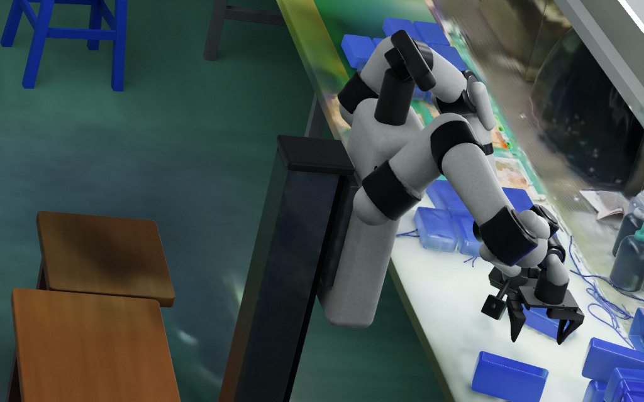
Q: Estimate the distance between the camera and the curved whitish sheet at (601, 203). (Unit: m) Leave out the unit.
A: 4.78
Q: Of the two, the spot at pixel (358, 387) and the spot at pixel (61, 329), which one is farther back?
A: spot at pixel (358, 387)
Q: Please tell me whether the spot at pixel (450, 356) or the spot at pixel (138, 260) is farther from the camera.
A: spot at pixel (138, 260)
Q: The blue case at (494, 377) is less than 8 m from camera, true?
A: yes
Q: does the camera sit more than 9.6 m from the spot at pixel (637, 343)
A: no
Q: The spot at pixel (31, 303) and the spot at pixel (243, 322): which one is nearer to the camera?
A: spot at pixel (243, 322)
